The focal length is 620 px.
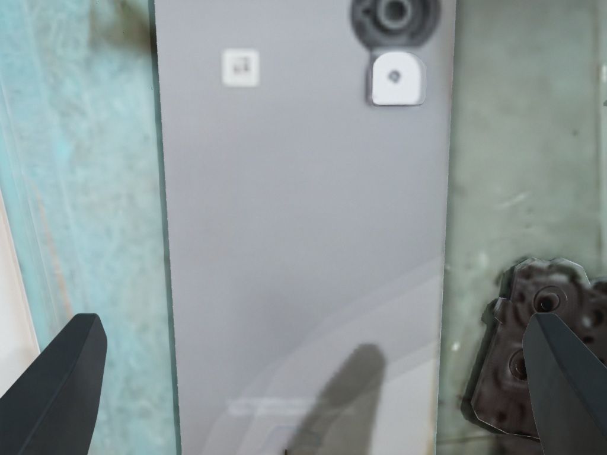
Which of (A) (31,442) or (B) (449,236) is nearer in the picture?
(A) (31,442)

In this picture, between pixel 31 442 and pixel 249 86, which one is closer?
pixel 31 442

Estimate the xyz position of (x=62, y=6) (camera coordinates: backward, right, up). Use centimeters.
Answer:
(-15.4, -6.0, 5.5)

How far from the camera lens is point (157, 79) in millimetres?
158

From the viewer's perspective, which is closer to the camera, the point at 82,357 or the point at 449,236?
the point at 82,357

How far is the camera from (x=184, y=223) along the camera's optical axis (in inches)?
6.40

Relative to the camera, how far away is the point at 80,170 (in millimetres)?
163

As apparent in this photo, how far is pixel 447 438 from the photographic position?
0.590ft

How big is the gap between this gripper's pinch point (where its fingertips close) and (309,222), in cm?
4.1

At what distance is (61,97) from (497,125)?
112 mm

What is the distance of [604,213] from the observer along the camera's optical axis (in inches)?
6.46

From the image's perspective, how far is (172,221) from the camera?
0.162 metres

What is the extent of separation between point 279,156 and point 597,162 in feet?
0.270

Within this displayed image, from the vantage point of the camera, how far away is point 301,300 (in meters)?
0.167

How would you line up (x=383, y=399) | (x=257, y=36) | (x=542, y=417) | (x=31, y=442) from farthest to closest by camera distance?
(x=383, y=399) → (x=257, y=36) → (x=542, y=417) → (x=31, y=442)

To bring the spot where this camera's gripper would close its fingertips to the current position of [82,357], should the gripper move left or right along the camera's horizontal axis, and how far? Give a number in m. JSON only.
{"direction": "left", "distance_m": 0.043}

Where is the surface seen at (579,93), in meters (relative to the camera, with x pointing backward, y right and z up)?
(-0.157, 0.070, 0.034)

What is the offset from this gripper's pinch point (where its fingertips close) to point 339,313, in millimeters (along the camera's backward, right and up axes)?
(-41, 7, -3)

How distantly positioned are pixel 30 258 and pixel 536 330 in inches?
5.01

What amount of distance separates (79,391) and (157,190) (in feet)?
0.213

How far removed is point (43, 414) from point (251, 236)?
0.243 ft

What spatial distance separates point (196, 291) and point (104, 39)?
0.069 meters

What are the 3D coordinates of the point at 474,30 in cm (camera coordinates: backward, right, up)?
(-15.4, 4.2, 4.9)

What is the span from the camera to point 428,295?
16.6cm

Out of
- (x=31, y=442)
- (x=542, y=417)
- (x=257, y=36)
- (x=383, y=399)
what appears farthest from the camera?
(x=383, y=399)

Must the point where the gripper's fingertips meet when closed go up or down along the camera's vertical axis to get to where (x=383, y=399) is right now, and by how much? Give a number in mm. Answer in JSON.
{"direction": "down", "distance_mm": 27}

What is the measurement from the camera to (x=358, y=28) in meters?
0.151
